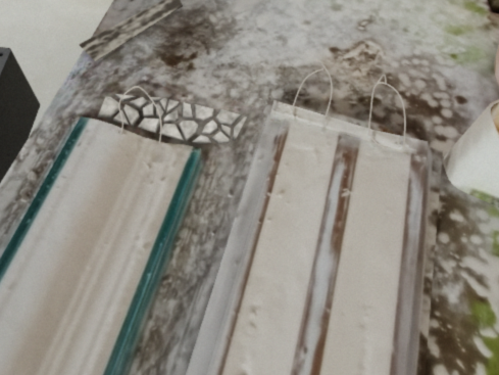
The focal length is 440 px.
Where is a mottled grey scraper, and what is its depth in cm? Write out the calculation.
Pixel: (117, 31)
Edge pixels: (87, 53), (181, 2)
Size in pixels = √((181 - 87)² + (53 - 2)²) = 107 px
Real size ≈ 13.7 cm
Depth = focal length · real size / size in pixels = 440 · 13.7 / 107 = 56.3 cm
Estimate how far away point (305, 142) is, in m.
0.43
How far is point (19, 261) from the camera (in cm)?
38.1
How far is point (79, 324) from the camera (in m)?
0.37
